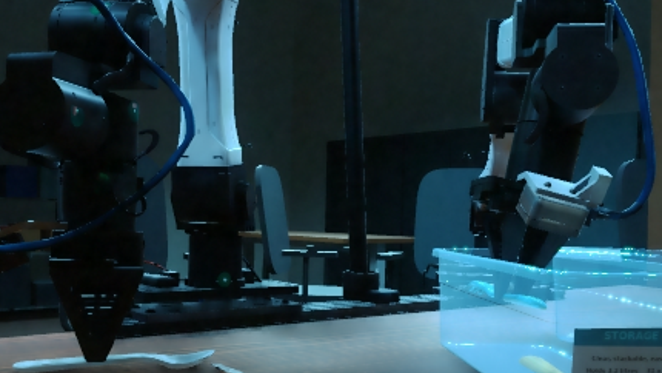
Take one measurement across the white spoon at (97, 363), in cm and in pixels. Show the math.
Physical size ≈ 15.1 cm
Opposite edges: (12, 367), (207, 358)
Size in the image = √((207 − 12)² + (367 − 358)²) = 195 px
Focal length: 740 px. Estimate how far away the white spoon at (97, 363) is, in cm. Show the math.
Distance = focal length × physical size ÷ size in the image = 740 × 15.1 ÷ 195 = 57.3 cm
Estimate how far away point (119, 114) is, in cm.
57.2
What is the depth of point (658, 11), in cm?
146.0
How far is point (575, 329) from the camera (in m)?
0.46
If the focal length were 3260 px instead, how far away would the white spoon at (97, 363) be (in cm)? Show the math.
Distance = focal length × physical size ÷ size in the image = 3260 × 15.1 ÷ 195 = 252.4 cm
